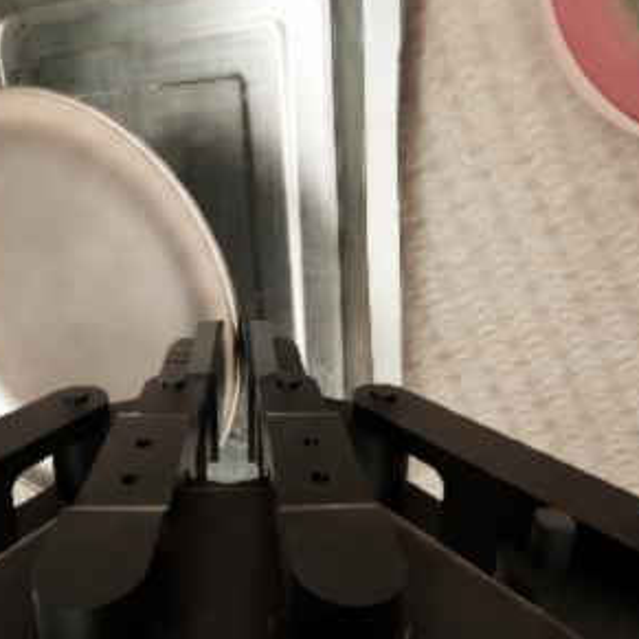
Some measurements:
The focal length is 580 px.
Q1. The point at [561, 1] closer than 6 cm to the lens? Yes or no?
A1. No

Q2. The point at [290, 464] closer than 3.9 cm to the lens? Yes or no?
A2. No

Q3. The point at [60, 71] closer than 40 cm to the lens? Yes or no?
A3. Yes

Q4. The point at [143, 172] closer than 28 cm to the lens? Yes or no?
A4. Yes

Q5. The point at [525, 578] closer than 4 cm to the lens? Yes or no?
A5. No

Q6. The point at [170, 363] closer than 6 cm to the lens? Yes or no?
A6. No

